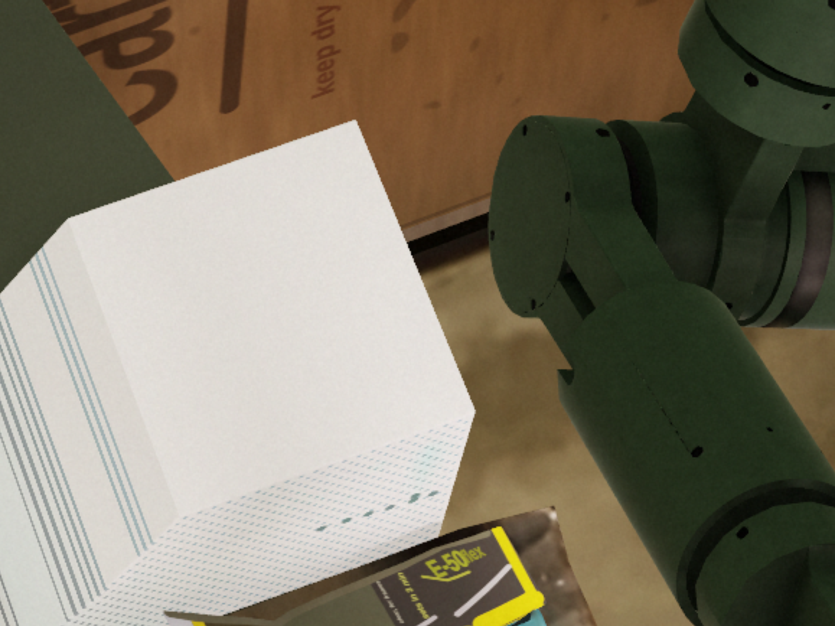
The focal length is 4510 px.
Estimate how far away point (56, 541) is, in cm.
162.8
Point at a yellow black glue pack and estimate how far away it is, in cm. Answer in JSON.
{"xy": [480, 603], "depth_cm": 164.7}
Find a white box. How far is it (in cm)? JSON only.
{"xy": [175, 472], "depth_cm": 157.6}
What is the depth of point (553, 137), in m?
1.505
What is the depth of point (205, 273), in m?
1.608
